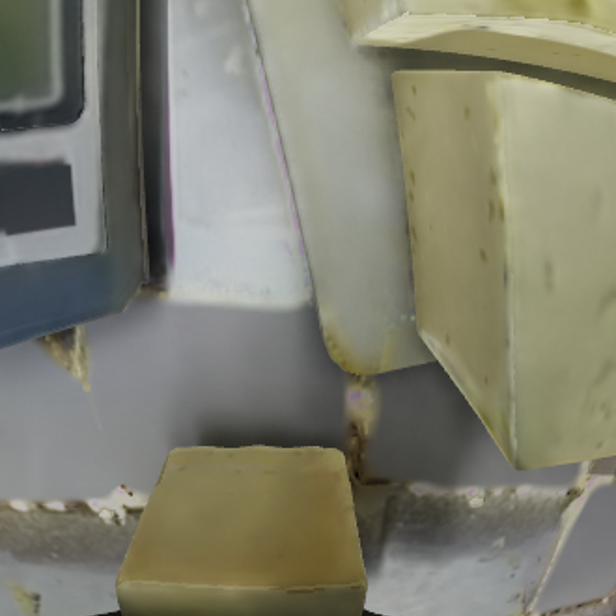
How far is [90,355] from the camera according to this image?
0.625 feet

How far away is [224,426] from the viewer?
0.21m

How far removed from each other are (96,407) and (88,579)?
10.1 centimetres

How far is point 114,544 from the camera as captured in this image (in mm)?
220

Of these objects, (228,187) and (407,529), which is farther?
(407,529)

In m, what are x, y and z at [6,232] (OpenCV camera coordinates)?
(-0.079, -0.022, 0.127)

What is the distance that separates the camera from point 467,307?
0.459ft

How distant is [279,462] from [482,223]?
9.6 centimetres

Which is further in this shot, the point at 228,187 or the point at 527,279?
the point at 228,187

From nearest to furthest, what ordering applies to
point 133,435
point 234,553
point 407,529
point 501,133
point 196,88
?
point 501,133 < point 234,553 < point 196,88 < point 133,435 < point 407,529

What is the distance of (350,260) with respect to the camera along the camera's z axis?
0.587ft

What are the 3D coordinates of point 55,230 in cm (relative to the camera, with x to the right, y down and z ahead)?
(-6.8, -2.3, 13.5)

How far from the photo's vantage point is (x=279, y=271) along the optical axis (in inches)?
7.44

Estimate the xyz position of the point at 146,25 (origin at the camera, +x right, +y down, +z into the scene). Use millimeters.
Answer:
(-51, -96, 157)

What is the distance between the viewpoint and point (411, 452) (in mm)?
219

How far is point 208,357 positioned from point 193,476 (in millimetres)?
52

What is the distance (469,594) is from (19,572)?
0.24 m

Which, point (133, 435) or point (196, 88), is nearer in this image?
point (196, 88)

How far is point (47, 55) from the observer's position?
0.12 metres

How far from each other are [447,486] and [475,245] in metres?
0.14

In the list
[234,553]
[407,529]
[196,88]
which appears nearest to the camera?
[234,553]

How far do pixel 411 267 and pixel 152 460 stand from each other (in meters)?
0.13

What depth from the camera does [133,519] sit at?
0.22m
